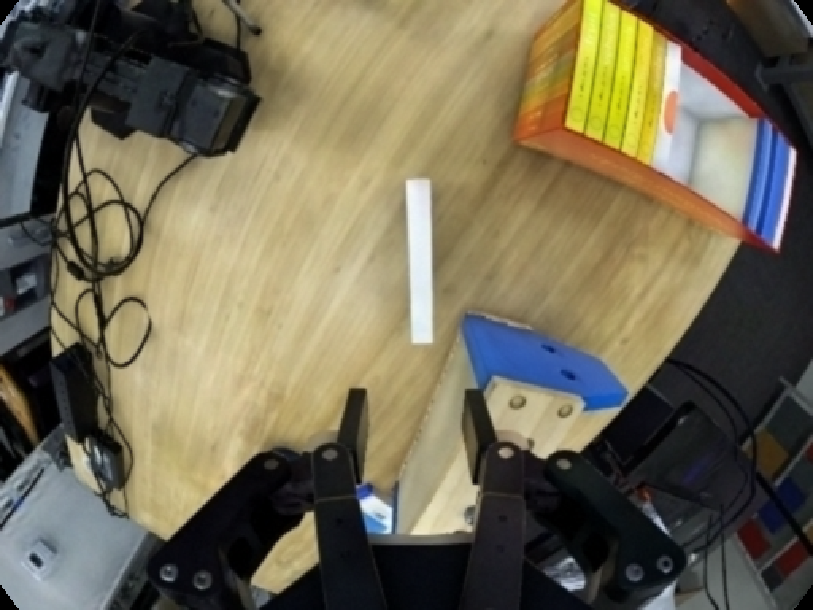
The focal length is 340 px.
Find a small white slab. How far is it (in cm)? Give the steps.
Position in the image: (421, 278)
Edge pixels: (418, 178), (421, 343)
Span in the image = √((421 − 418)² + (343 − 178)²) = 165 px
True span ≈ 10.0 cm
Depth = focal length × true span ÷ span in the image = 340 × 10.0 ÷ 165 = 20.6 cm
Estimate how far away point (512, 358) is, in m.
0.232
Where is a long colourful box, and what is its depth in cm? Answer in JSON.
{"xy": [540, 116], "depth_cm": 18.8}
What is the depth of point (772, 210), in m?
0.161
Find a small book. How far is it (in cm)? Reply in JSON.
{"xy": [624, 62], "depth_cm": 13.9}
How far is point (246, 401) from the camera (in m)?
0.348
